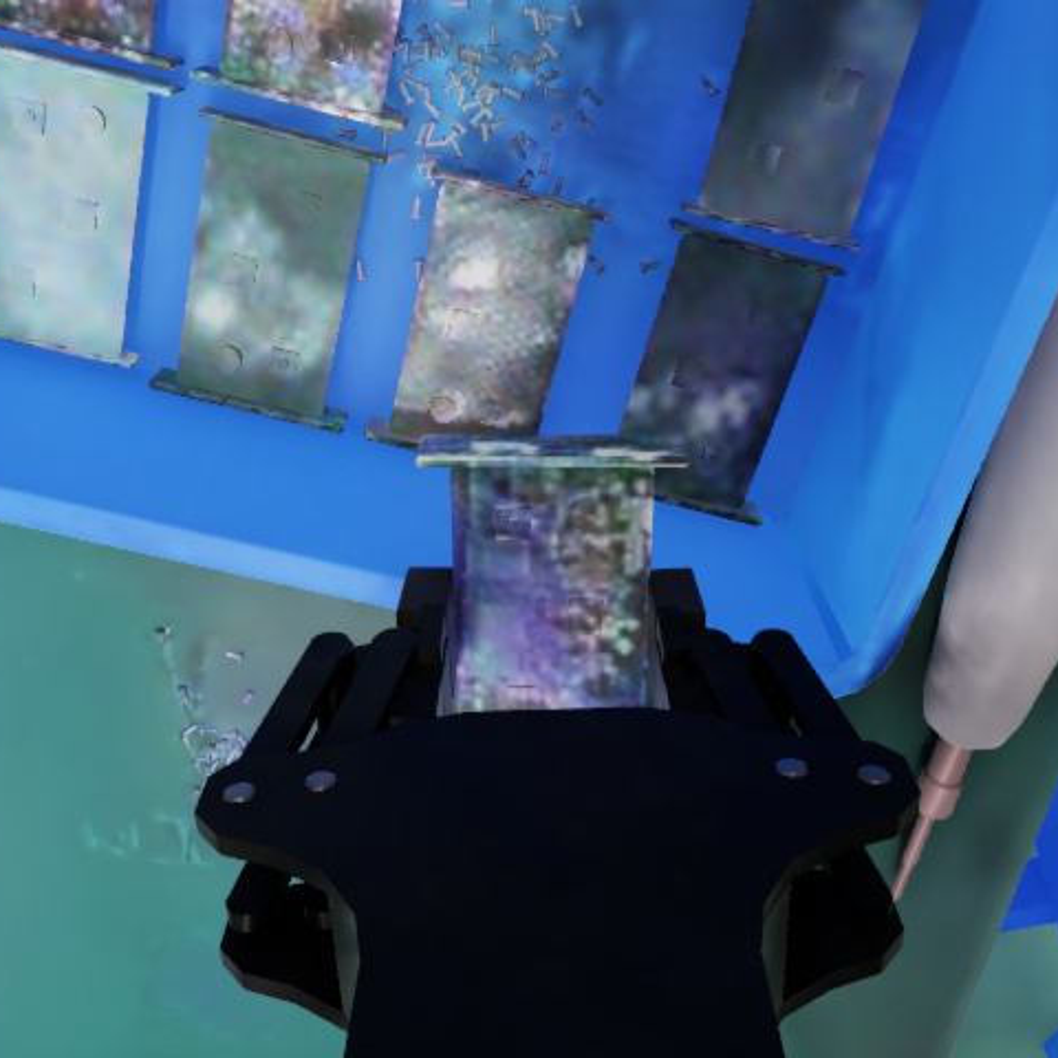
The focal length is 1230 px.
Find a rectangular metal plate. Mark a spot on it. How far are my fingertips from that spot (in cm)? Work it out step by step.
Where the fingertips would meet: at (551, 604), depth: about 22.4 cm
Rectangular metal plate: at (805, 175), depth: about 26.4 cm
Ahead = object depth - fingertip depth = 26.4 - 22.4 = 4.0 cm
Right of the fingertips: about 5.5 cm
Down from the fingertips: about -9.0 cm
Straight-line distance = sqrt(ahead^2 + right^2 + down^2) = sqrt(4.0^2 + 5.5^2 + (-9.0)^2) = 11.3 cm
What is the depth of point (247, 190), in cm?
26.5
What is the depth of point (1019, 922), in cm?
113.3
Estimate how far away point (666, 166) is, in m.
0.271
